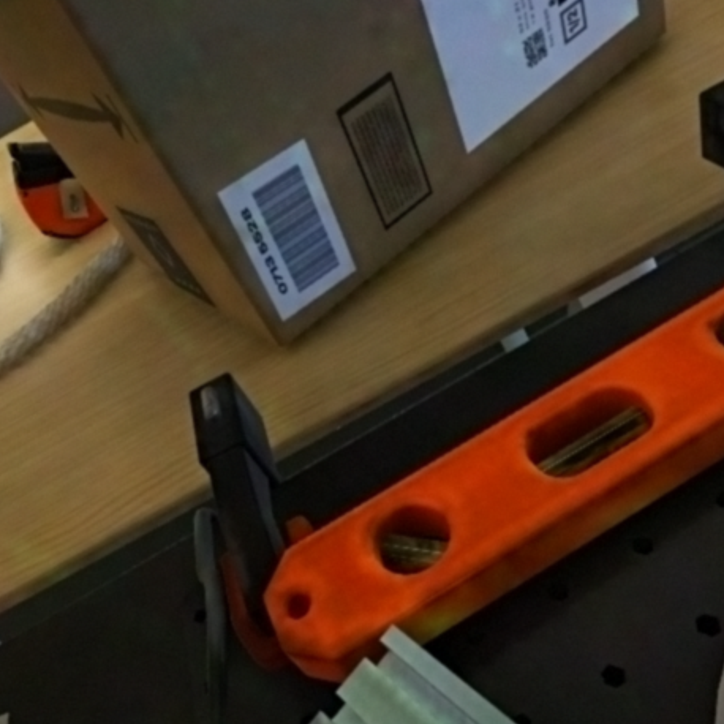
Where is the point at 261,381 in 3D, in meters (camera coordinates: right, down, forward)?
(-0.053, 0.011, 0.363)

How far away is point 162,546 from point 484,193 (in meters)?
1.605

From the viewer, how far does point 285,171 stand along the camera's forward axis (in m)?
0.333

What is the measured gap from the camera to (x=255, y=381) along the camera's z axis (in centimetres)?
36.5

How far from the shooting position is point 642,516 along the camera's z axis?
18.5 cm

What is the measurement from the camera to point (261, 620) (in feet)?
0.635

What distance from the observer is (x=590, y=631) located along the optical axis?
16.8 cm

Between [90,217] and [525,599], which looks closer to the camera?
[525,599]

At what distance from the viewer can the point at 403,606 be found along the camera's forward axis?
164 millimetres

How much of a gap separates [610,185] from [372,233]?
12.8 centimetres

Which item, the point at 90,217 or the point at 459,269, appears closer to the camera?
the point at 459,269

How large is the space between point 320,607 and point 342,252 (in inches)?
9.09

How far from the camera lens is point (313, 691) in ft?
0.604

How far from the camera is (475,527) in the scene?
0.570 feet

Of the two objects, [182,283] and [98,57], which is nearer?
[98,57]

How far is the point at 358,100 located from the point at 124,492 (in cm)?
22.6

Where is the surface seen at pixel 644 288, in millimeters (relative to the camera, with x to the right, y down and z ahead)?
(109, -28, 265)
